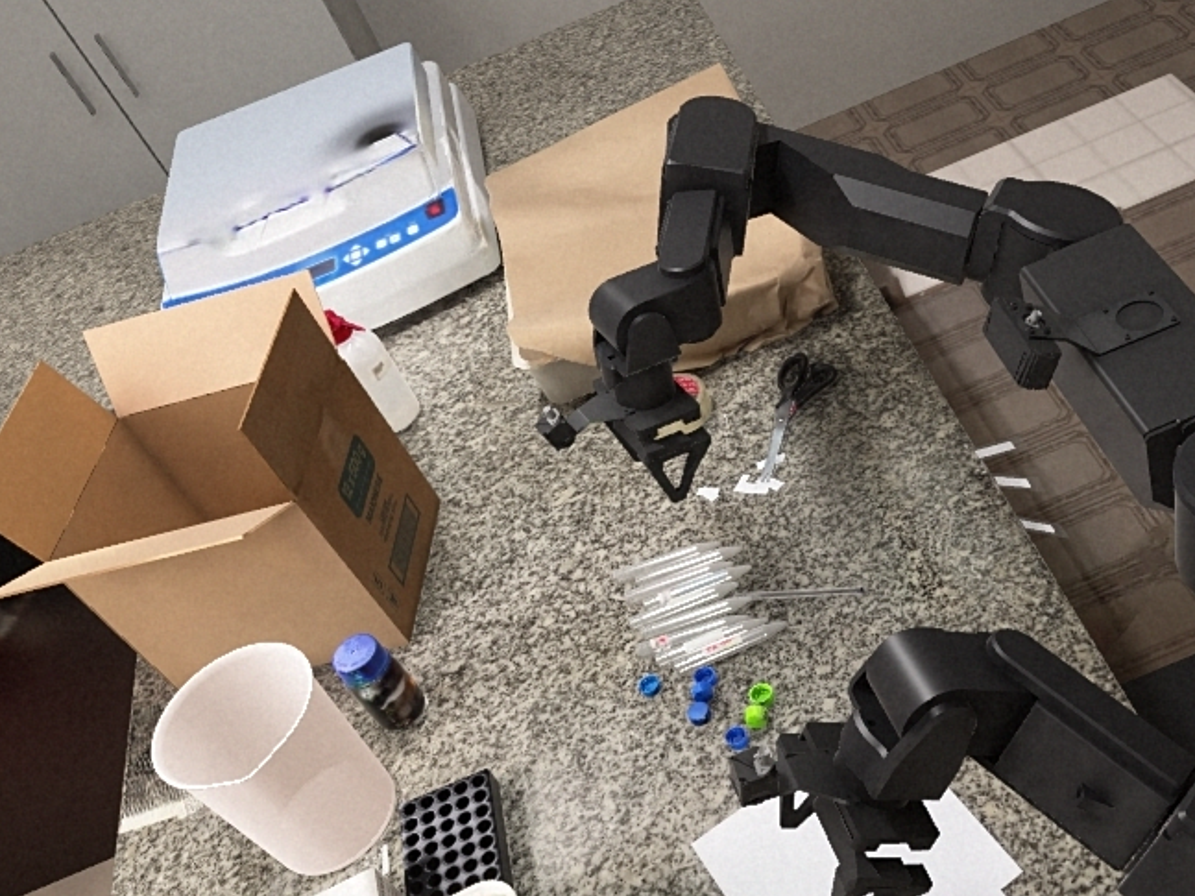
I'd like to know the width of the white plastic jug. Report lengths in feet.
0.5 feet
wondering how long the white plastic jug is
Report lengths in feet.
0.8 feet
